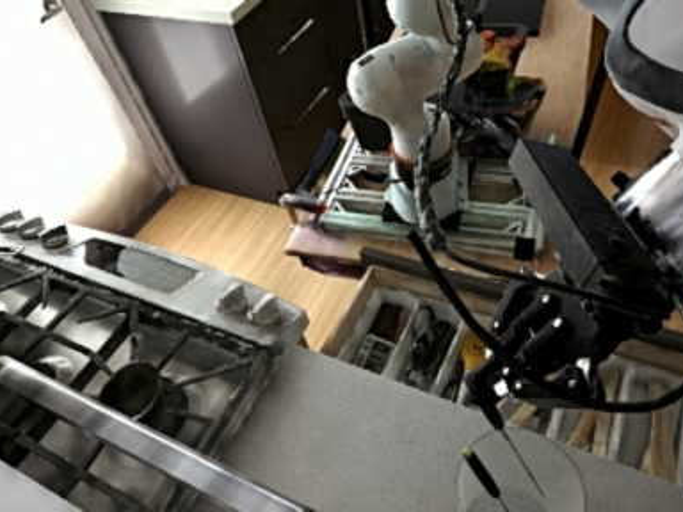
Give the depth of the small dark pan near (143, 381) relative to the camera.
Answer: ~82.7 centimetres.
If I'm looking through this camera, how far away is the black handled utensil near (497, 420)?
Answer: ~45.2 centimetres.
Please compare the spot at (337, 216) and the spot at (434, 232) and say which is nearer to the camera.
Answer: The spot at (434, 232).
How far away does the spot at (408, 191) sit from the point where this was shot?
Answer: ~110.7 centimetres.
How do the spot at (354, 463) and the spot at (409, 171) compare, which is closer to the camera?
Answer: The spot at (354, 463).
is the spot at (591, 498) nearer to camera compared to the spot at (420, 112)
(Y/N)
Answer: Y.
